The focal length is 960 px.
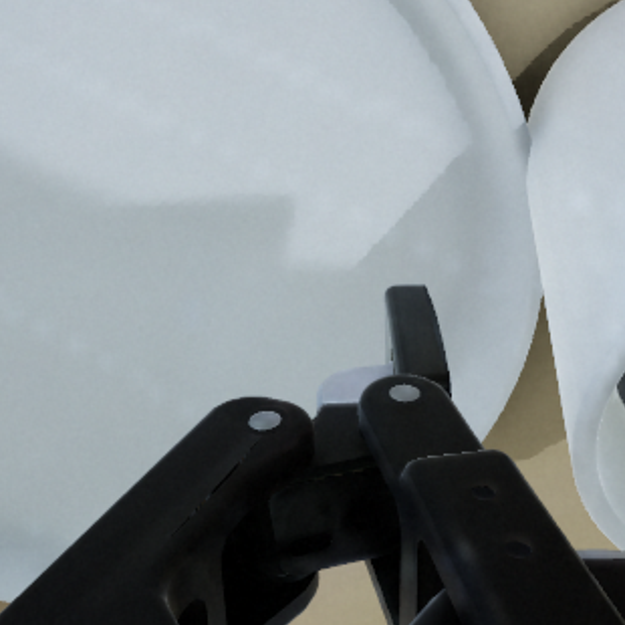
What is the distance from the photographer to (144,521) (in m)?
0.103

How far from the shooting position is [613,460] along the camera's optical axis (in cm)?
17.6

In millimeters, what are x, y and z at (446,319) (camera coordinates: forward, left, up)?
(258, -36, -2)

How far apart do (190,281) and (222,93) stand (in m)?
0.056

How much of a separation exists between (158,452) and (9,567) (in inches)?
2.93

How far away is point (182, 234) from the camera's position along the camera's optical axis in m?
0.243

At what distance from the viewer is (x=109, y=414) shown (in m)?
0.285

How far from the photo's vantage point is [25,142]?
0.227m

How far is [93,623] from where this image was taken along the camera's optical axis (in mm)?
88

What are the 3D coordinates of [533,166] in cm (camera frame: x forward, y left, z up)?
(20.2, -4.7, 3.1)

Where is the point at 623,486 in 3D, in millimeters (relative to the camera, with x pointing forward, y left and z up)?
(174, -56, -31)

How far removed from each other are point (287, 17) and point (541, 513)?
14.2cm

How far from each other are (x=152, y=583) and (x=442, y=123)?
0.499 feet

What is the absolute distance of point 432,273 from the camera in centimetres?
24.8

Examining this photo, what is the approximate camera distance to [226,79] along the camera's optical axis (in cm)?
21.5

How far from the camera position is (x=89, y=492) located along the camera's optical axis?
309 millimetres
